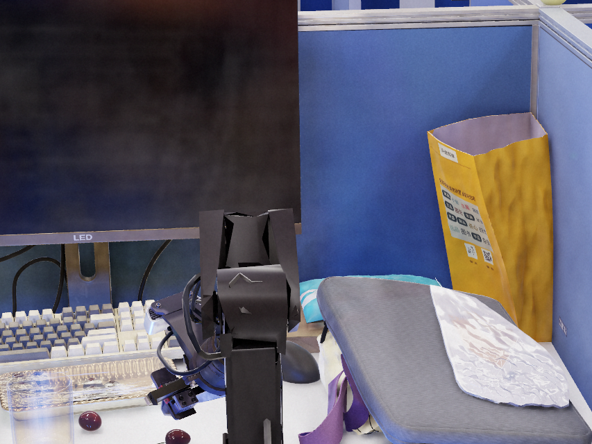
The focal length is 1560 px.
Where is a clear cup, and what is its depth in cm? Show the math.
Position in the image: (41, 423)
Edge pixels: (9, 409), (72, 406)
Apparent size = √((72 - 9)² + (409 - 406)²) = 63 px
Physical size ≈ 7.6 cm
Distance from the camera = focal length · physical size / apparent size = 1560 · 7.6 / 63 = 188.2 cm
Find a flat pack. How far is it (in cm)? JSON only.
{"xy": [500, 367], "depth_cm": 196.1}
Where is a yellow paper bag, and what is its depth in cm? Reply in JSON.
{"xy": [512, 212], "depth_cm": 217.6}
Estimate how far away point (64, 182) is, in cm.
215.0
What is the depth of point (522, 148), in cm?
218.1
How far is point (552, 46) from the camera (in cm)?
216.9
